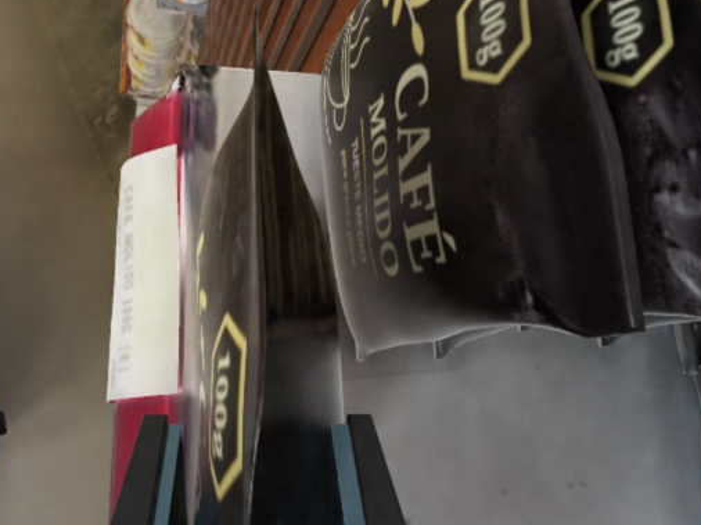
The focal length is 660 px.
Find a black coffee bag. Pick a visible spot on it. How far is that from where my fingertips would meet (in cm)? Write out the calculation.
Where the fingertips would meet: pixel (257, 480), depth ≈ 12.0 cm
Black coffee bag: pixel (288, 412), depth ≈ 9.8 cm
Forward = object depth - fingertip depth = 9.8 - 12.0 = -2.2 cm
Right of the fingertips ≈ 0.5 cm
Down from the fingertips ≈ -2.0 cm
Total distance = sqrt(forward^2 + right^2 + down^2) = sqrt((-2.2)^2 + 0.5^2 + (-2.0)^2) = 3.0 cm
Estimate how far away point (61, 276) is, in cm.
146.0
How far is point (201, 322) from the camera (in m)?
0.12
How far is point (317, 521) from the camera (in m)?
0.10
